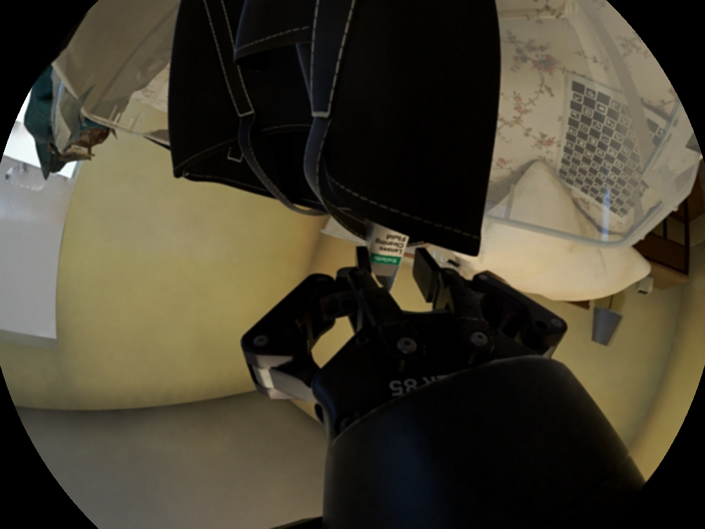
Work out how far the grey lampshade at (606, 330) is from the camera's viewpoint. Give it in inches. Number only. 33.8
Work out how far pixel (197, 319) is from the camera's viewpoint. Give it in inches. Number only. 55.3
Work out how far pixel (344, 42) is from the camera's viewpoint. Give it in inches. Number only. 3.3
Work out how far pixel (570, 295) is from the camera's viewpoint. Give it in inches. Number only. 23.6
Work out how far pixel (292, 93) is from the camera's viewpoint. Give it in inches. Number only. 8.8
Work out how far pixel (220, 285) is from the camera's viewpoint. Give it in inches. Number only. 59.1
How much distance lies between the grey lampshade at (606, 330) and pixel (197, 319), point to point? Give it in inches. Number only. 97.4
hey which is further back, pixel (343, 110) or pixel (268, 173) pixel (268, 173)
